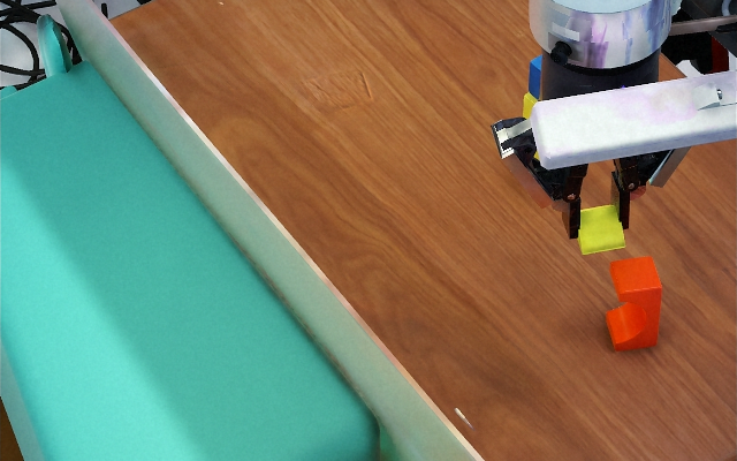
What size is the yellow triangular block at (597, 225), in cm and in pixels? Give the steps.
Real size ≈ 2.9 cm
Edges: (595, 207), (602, 251)
Size in the image = √((602 − 595)² + (251 − 207)²) = 45 px
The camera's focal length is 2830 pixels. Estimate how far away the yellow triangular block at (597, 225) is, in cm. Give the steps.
Depth = focal length × real size ÷ size in the image = 2830 × 2.9 ÷ 45 = 182.4 cm
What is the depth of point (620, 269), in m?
1.883
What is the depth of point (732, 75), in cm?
171.2
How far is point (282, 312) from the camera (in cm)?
193.5
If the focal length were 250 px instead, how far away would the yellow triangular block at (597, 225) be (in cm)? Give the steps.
Depth = focal length × real size ÷ size in the image = 250 × 2.9 ÷ 45 = 16.1 cm
